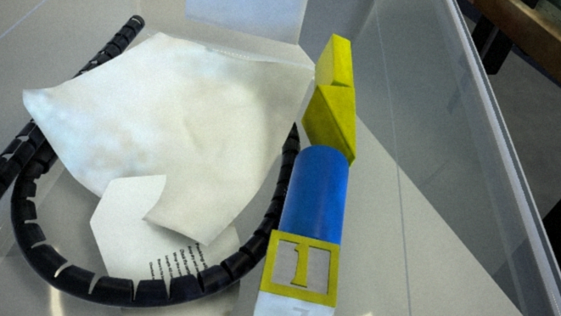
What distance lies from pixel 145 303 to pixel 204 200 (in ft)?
0.191

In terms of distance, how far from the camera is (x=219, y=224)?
0.214 m

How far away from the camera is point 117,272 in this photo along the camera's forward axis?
0.653 ft

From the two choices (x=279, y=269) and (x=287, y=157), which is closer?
(x=279, y=269)

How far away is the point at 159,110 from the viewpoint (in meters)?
0.272

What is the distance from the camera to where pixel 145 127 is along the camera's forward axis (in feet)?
0.854

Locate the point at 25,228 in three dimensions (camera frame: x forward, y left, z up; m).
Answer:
(0.195, 0.104, -0.029)

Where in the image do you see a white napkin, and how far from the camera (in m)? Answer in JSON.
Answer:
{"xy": [232, 105], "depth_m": 0.279}

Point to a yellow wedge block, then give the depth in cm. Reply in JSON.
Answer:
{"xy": [322, 126], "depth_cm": 27.1}

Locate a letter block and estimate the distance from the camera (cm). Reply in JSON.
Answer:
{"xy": [307, 289], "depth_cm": 17.6}

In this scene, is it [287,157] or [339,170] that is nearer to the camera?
[339,170]

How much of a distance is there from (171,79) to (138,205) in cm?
9.7

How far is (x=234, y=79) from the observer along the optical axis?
294mm

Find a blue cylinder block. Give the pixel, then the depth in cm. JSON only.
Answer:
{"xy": [315, 185], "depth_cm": 21.6}

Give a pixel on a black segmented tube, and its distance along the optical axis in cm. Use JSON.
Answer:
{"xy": [201, 286], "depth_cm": 20.0}

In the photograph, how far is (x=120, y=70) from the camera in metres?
0.283

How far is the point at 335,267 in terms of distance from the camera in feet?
0.605

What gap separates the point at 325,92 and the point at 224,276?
0.128 m

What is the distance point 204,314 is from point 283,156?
100 mm

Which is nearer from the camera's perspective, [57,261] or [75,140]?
[57,261]

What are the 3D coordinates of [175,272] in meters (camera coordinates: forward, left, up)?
(0.204, 0.045, -0.049)

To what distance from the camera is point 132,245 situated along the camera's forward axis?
209 millimetres

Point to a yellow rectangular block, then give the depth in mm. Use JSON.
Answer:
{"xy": [337, 72], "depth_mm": 292}
